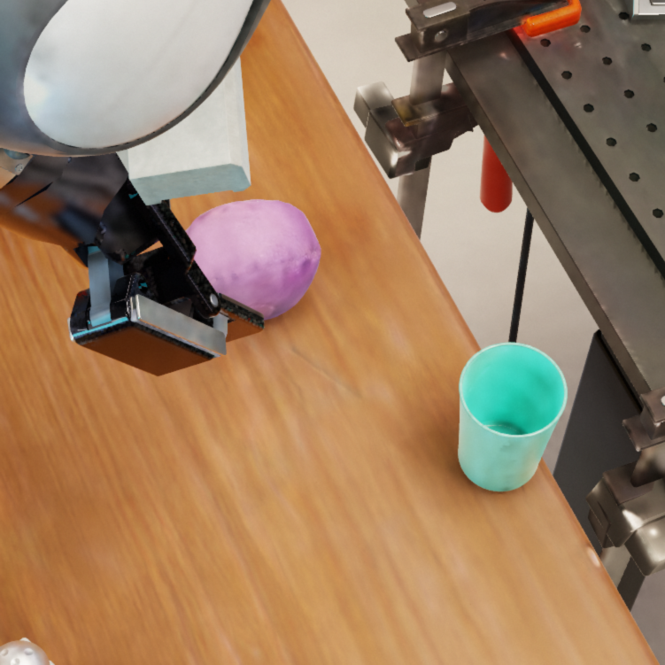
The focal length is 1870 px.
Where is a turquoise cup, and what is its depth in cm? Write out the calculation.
Location: (491, 454)
Edges: (459, 416), (559, 417)
Span in the image = √((559 − 459)² + (417 − 416)²) = 100 px
True span ≈ 4.6 cm
Distance = focal length × true span / span in the image = 1870 × 4.6 / 100 = 86.0 cm
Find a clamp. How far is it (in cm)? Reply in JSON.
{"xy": [630, 503], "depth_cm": 93.5}
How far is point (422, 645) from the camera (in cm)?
83.8
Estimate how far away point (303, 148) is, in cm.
98.9
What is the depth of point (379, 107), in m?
1.100
